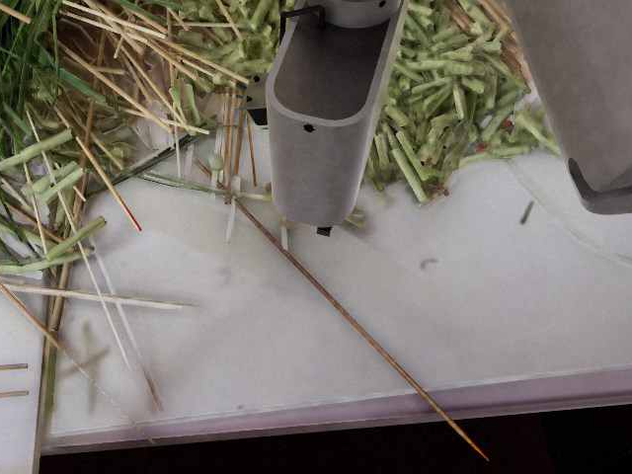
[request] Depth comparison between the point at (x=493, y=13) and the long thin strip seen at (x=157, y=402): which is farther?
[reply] the point at (x=493, y=13)
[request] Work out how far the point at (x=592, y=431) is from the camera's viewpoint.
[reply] 41.1 inches
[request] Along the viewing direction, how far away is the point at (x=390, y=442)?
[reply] 47.1 inches
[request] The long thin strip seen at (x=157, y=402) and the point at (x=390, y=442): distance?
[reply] 31.5 inches
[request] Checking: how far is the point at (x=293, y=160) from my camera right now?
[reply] 13.5 inches
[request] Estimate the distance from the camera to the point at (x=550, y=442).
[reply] 47.1 inches
